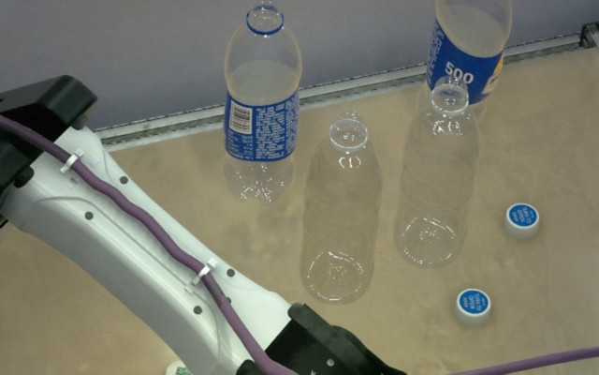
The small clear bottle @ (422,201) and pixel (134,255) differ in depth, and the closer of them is pixel (134,255).
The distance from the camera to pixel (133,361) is 5.1 ft.
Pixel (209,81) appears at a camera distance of 5.9 ft.
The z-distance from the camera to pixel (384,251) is 5.4 ft.
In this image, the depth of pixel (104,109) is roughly 5.8 ft.
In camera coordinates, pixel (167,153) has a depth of 5.6 ft.
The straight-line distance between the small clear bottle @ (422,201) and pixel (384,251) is 0.3 ft.
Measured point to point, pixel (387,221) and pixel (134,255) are 1.9 ft apart.
